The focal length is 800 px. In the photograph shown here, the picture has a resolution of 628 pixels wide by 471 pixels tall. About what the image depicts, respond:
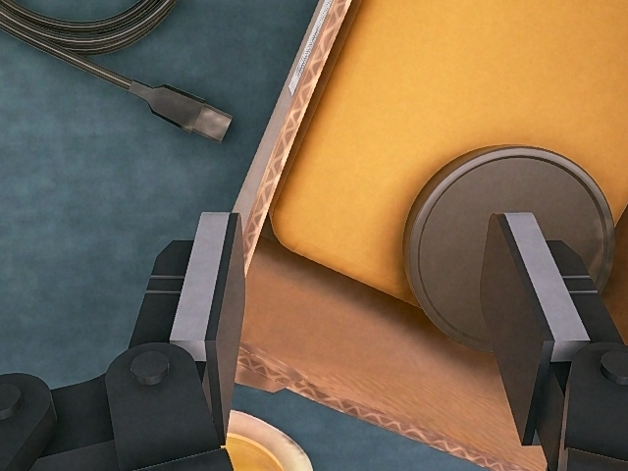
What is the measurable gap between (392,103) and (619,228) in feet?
0.318

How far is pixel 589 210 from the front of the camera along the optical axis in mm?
267

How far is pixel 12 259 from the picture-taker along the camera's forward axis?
0.329 m

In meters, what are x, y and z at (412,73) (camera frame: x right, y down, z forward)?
(0.033, -0.054, 0.264)

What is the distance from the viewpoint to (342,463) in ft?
1.197

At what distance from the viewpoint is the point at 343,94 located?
263 millimetres

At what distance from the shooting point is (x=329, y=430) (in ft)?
1.183

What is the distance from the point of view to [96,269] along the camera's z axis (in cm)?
33.4

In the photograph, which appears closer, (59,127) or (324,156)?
(324,156)

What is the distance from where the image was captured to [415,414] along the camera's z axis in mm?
199

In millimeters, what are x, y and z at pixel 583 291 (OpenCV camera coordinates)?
(44, 9, 129)

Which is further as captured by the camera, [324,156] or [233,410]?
[233,410]

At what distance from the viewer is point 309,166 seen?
26.7 cm

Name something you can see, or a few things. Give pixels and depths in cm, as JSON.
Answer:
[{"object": "cable", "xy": [56, 43], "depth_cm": 30.5}]

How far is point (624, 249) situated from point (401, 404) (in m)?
0.123

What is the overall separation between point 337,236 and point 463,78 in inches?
2.68

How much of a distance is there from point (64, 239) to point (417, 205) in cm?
15.3

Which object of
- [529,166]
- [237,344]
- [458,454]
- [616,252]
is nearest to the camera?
[237,344]
